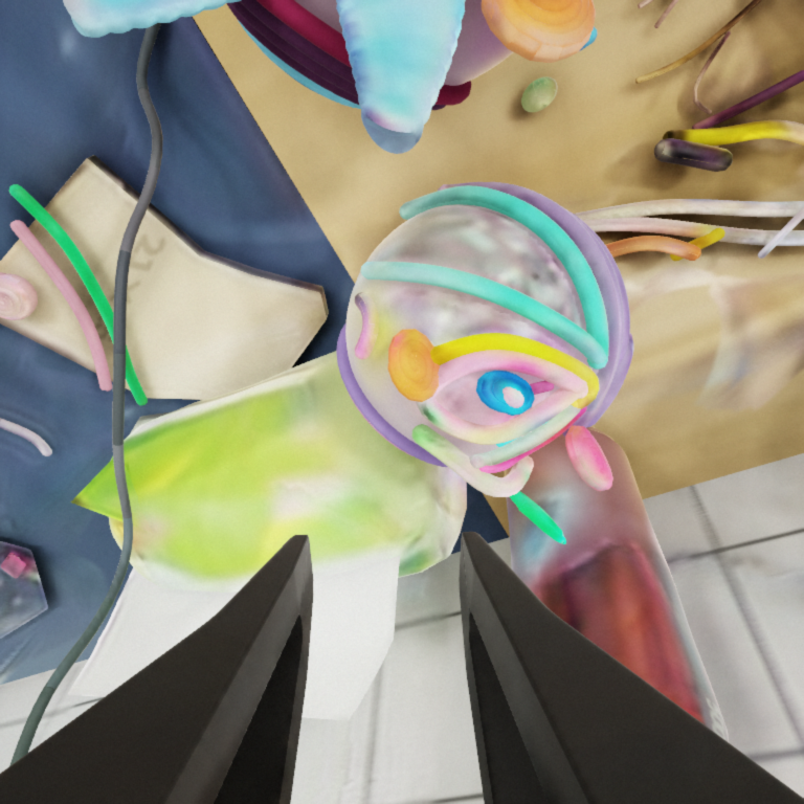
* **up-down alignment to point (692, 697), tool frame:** down 103 mm
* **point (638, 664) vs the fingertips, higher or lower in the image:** lower
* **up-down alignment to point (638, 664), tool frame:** down 98 mm
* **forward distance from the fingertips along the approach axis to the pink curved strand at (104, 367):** 199 mm
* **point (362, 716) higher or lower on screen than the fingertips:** lower
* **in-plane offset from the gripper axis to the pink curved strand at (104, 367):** left 149 mm, then down 49 mm
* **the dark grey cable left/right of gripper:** left
